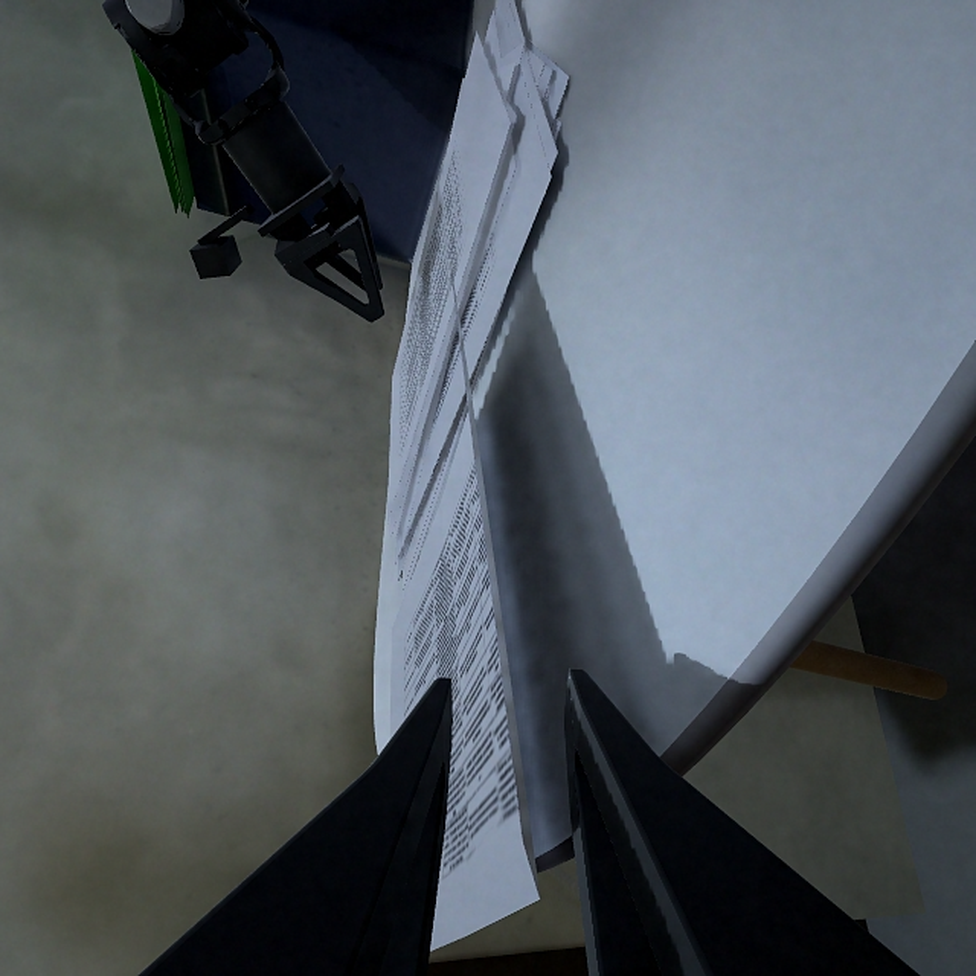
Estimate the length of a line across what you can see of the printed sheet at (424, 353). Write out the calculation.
Physical size ~ 33.0 cm
Edge pixels: (387, 507), (494, 75)
Size in the image = sqrt((494 - 387)**2 + (507 - 75)**2) = 445 px
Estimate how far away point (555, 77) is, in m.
0.249
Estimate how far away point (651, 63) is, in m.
0.167
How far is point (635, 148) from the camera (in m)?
0.170
